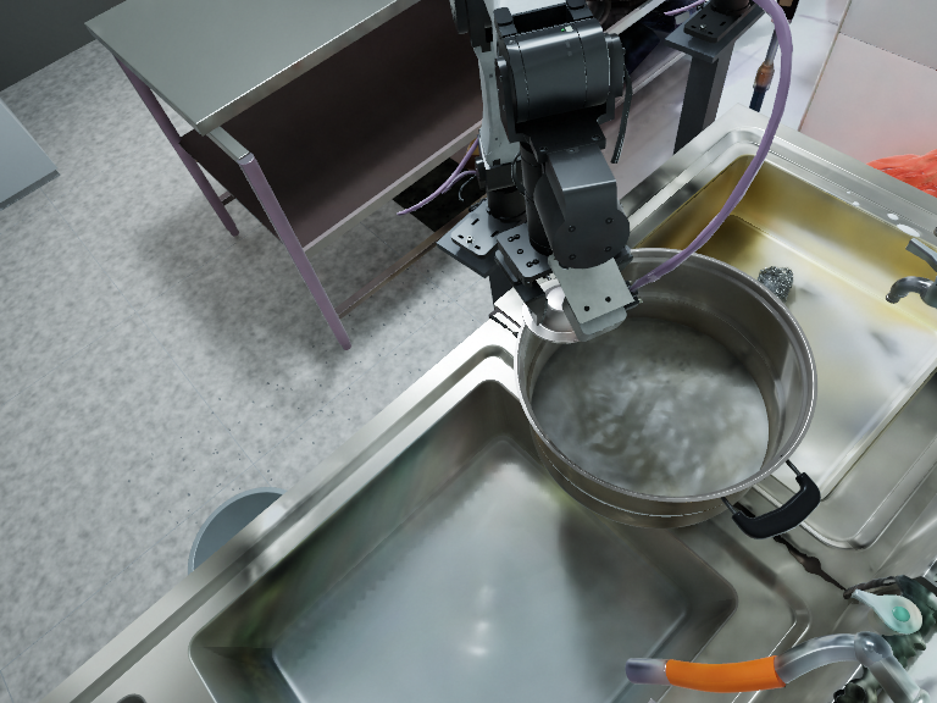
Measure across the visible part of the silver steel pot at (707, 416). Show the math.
Physical span: about 30.6 cm
Opposite edges: (547, 470), (814, 361)
Span in the image = sqrt((814 - 547)^2 + (470 - 361)^2) = 288 px
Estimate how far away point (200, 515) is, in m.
1.805
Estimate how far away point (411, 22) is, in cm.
217.4
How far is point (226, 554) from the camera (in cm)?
79.6
